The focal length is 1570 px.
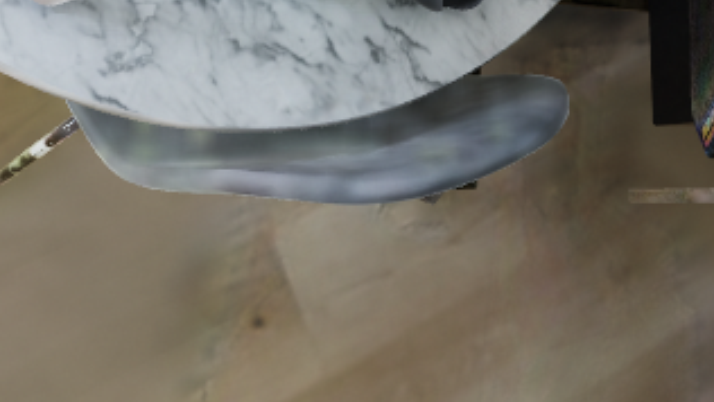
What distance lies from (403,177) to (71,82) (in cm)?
30.0

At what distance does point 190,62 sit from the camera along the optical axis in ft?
4.385

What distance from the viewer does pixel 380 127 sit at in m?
1.568

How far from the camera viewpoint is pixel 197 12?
1.341 meters

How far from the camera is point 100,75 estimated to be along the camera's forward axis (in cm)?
129.3

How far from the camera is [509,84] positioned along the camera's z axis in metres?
1.602

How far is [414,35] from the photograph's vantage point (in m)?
1.457

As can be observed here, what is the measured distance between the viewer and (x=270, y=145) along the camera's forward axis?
157.3cm

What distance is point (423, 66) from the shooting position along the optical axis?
1462mm

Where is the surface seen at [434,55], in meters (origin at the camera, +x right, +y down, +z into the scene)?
(0.073, -0.136, 1.468)

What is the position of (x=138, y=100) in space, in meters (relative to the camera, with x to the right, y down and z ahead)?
(-0.182, -0.084, 1.311)

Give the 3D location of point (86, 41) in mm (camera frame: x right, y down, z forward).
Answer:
(-221, -130, 1288)

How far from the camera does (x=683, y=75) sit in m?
2.366
